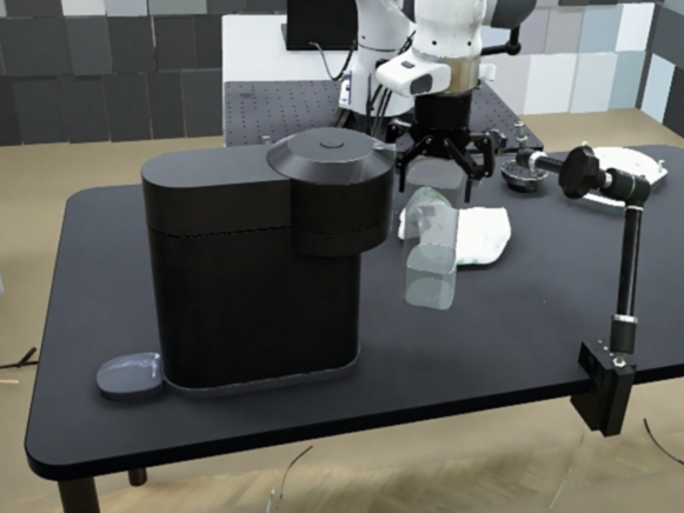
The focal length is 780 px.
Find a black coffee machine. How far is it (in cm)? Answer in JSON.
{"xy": [273, 228], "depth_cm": 87.9}
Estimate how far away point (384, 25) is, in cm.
161.5
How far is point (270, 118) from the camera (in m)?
1.766
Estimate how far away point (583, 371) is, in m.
1.045
